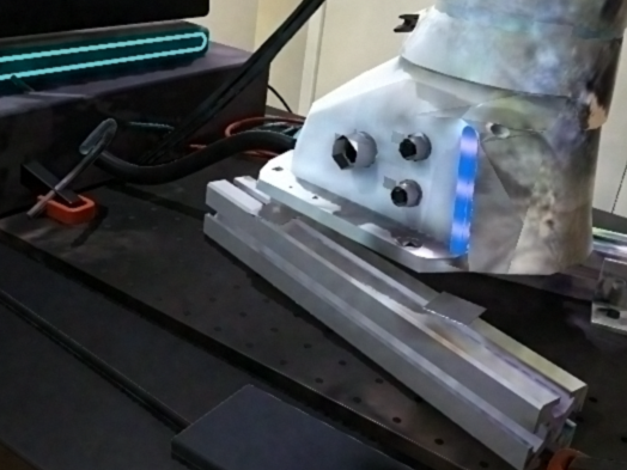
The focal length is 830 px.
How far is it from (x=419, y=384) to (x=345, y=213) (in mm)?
114

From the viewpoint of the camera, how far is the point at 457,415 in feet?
1.494

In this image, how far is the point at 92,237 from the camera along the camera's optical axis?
1.984 ft

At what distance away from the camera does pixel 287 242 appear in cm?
54.9

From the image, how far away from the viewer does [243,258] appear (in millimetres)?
595

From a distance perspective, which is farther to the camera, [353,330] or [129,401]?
[353,330]

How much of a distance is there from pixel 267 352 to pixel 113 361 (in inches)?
3.61

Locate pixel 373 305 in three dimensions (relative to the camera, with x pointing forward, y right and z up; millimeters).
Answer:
(493, 35, -42)

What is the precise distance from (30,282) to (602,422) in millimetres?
370

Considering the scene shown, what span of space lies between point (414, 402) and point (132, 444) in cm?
15.8

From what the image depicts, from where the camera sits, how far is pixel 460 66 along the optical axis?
1.519 ft

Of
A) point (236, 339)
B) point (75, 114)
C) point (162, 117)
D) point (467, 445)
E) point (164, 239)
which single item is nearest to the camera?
point (467, 445)

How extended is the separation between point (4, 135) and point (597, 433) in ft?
1.502

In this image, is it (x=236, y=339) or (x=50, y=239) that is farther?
(x=50, y=239)

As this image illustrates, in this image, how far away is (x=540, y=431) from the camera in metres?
0.429

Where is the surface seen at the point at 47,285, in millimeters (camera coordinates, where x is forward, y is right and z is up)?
(554, -181, -34)

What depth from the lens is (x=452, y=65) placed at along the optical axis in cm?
46.5

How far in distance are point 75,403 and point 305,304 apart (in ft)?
0.543

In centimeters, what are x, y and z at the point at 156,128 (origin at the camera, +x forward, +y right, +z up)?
(74.0, -14.2, 9.6)

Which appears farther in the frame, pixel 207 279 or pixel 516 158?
pixel 207 279

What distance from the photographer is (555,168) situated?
18.74 inches

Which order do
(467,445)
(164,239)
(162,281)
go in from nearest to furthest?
(467,445) → (162,281) → (164,239)

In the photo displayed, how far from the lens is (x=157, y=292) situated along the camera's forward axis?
54.5cm
